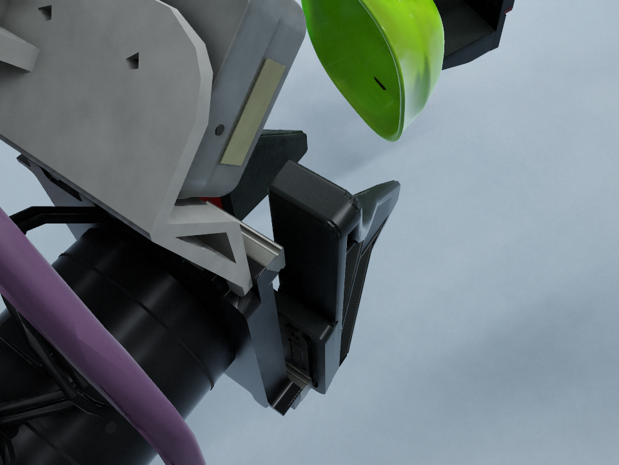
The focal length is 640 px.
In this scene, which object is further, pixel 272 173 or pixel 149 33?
pixel 272 173

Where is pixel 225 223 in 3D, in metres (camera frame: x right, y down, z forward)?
(-0.016, -0.002, 0.120)

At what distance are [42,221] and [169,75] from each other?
5.7cm

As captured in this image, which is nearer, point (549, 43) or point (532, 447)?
point (532, 447)

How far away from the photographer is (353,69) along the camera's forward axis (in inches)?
14.91

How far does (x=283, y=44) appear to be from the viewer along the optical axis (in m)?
0.11

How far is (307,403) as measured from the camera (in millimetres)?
423

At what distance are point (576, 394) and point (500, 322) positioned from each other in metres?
0.07

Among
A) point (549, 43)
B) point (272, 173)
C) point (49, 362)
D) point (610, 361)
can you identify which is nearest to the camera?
point (49, 362)

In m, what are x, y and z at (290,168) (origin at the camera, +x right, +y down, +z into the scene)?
(-0.004, -0.015, 0.150)

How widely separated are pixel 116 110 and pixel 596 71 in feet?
1.84

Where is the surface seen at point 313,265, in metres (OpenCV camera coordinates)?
(0.001, 0.008, 0.163)

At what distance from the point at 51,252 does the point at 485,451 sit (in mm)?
340

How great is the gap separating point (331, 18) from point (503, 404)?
265mm

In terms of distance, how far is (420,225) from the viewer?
49.2 cm

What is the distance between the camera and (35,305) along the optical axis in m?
0.07

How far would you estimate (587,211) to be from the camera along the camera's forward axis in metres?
0.49

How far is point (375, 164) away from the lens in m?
0.52

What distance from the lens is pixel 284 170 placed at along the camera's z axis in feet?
0.49

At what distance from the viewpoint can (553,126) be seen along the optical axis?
539 millimetres

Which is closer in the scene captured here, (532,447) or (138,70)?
(138,70)

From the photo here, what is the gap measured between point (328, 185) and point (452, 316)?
32.8cm

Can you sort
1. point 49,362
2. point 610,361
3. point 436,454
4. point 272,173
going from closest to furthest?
point 49,362
point 272,173
point 436,454
point 610,361
